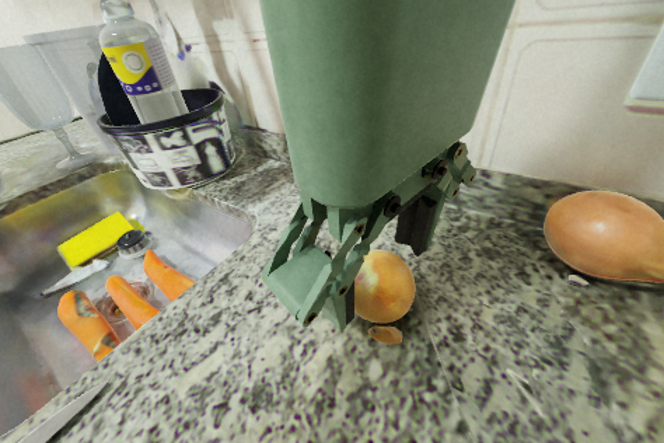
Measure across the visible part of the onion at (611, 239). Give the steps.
Physical span: about 5.9 cm
Endpoints: (609, 278), (615, 192)
Span in the image = sqrt((615 - 609)^2 + (278 - 192)^2) = 86 px
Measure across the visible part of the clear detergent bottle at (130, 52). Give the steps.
Physical span: about 6.2 cm
Endpoints: (109, 64), (159, 37)
Span in the image = sqrt((159 - 109)^2 + (64 - 37)^2) = 57 px
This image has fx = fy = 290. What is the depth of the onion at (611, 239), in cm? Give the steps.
Distance from the camera = focal length * physical span / span in the image = 290 * 5.9 / 86 = 19.9 cm
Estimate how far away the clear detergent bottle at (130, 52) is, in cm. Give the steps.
Distance from the camera = focal length * physical span / span in the image = 290 * 6.2 / 57 = 31.5 cm
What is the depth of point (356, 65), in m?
0.07
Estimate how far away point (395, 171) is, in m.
0.10
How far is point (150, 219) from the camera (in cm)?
55.9
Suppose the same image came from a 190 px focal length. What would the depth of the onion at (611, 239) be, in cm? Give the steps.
Distance from the camera = focal length * physical span / span in the image = 190 * 5.9 / 86 = 13.0 cm
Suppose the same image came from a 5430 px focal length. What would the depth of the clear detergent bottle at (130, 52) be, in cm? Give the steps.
Distance from the camera = focal length * physical span / span in the image = 5430 * 6.2 / 57 = 590.6 cm
